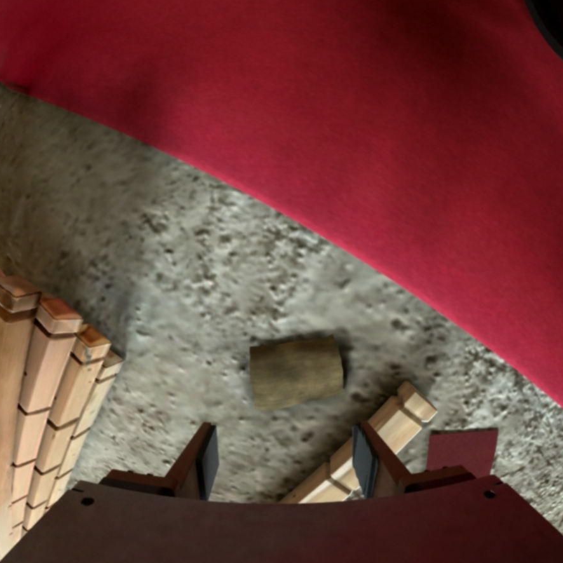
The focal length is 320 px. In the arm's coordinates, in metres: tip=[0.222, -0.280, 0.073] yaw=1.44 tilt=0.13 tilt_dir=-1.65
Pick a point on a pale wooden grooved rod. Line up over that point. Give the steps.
Pale wooden grooved rod: at (403, 415)
Where the gripper would land: (295, 401)
Offset right in the image: about 0.075 m
Offset up in the image: about -0.001 m
Image right, in the arm's axes = (cos(yaw), sin(yaw)) = (cos(1.44), sin(1.44)) = (0.130, 0.991)
Image up, in the arm's axes = (-sin(yaw), cos(yaw)) = (-0.991, 0.130)
Move = offset right * image right + offset up * image up = 0.075 * (0.130, 0.991) + (-0.001) * (-0.991, 0.130) = (0.011, 0.074) m
Target = tip + move = (0.222, -0.280) + (0.011, 0.074) = (0.233, -0.206) m
Distance to move = sqrt(0.011^2 + 0.074^2) = 0.075 m
Lined up before moving (within 0.02 m)? 0.075 >= 0.02, so no
